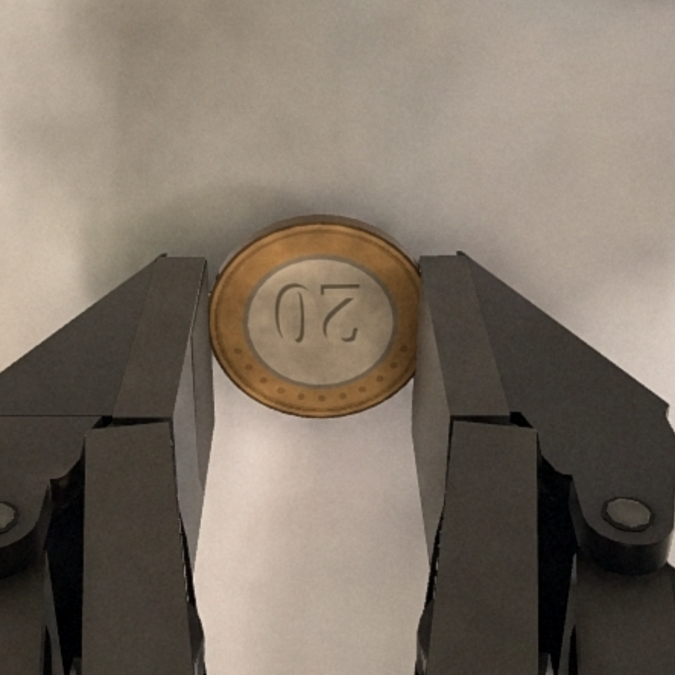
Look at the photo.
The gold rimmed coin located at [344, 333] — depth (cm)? 14.6cm
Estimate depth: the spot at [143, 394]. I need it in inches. 4.5in
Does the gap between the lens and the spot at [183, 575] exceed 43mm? yes
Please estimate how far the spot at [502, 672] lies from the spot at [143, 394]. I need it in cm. 4.8cm
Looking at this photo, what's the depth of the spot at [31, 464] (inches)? 4.1in
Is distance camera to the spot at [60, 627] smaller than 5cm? no
